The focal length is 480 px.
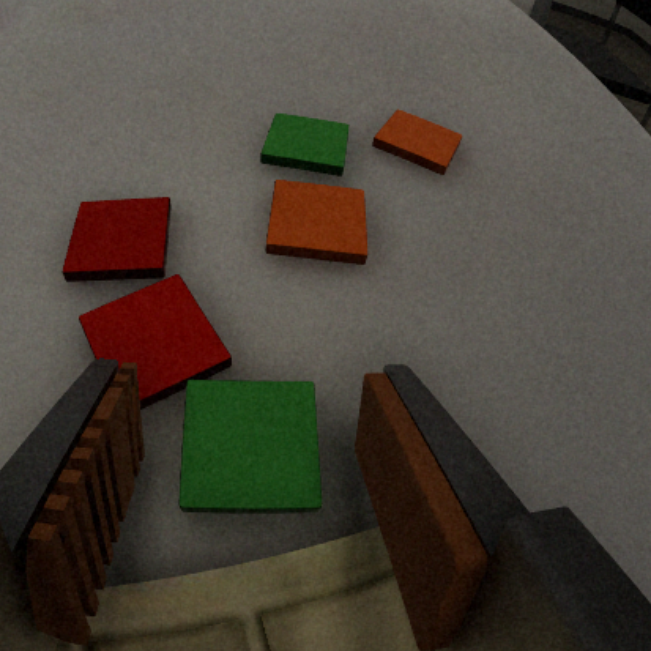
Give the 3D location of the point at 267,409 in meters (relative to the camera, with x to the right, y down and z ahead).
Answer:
(-0.011, 0.016, 0.089)

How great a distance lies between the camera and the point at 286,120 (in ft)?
0.479

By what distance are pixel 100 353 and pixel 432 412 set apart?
66mm

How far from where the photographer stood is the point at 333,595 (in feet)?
0.230

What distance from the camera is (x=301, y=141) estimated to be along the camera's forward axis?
0.459 feet

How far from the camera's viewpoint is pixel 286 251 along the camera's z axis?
0.377ft

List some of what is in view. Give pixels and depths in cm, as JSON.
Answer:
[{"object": "red square tile", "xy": [175, 349], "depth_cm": 9.3}, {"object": "green square tile", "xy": [227, 456], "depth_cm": 8.3}, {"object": "orange square tile", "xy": [314, 208], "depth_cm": 12.2}]

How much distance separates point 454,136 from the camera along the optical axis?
0.155 metres

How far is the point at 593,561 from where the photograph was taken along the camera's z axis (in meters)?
0.029

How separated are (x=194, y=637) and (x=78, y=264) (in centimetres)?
8.4

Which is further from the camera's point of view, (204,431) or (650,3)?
(650,3)

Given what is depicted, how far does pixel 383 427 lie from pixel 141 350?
5.5 cm

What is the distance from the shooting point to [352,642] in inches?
2.67

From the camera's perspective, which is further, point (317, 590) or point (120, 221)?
point (120, 221)

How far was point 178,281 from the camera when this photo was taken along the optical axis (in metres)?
0.103

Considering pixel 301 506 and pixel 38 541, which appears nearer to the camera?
pixel 38 541

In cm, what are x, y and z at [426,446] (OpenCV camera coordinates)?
(1.2, 1.4, 5.3)

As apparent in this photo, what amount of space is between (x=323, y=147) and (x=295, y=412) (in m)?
0.086
